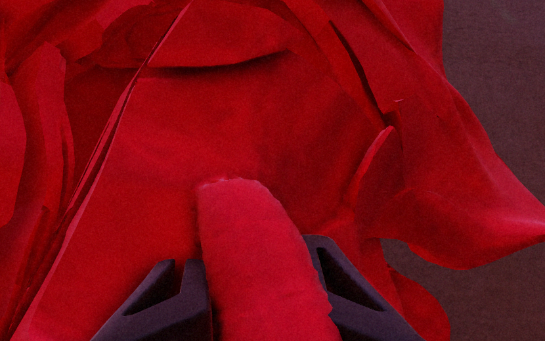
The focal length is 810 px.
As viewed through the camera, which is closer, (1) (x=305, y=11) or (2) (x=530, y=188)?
(1) (x=305, y=11)

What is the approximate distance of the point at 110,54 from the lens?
16.1 cm

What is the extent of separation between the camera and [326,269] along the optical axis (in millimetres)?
90

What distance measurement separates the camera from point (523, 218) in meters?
0.153

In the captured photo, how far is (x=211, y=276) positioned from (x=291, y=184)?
0.085 feet

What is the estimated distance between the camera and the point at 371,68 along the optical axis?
0.404ft

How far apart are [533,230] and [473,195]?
0.039 feet

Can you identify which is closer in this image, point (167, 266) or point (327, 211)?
point (167, 266)

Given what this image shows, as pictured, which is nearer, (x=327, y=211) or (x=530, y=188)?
(x=327, y=211)

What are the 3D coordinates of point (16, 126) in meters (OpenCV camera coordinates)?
(-0.034, -0.006, 0.106)

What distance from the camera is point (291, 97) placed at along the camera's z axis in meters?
0.102

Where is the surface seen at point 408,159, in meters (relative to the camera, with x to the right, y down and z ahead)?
(0.021, -0.002, 0.127)

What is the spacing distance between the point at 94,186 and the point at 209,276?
0.021m

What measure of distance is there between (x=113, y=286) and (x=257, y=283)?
0.079 feet

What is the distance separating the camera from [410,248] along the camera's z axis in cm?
13.8

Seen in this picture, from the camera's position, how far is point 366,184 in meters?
0.110

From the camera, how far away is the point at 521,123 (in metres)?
0.371

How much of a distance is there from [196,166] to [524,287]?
26.3 cm

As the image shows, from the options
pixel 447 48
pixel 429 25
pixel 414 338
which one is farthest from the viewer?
pixel 447 48

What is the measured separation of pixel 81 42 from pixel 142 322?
0.231 feet

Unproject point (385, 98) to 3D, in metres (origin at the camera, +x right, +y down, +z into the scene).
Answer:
(0.017, -0.011, 0.125)

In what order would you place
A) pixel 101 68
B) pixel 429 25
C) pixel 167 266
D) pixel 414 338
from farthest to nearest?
pixel 429 25, pixel 101 68, pixel 167 266, pixel 414 338

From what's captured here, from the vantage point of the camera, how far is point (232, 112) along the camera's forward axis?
9.7 centimetres
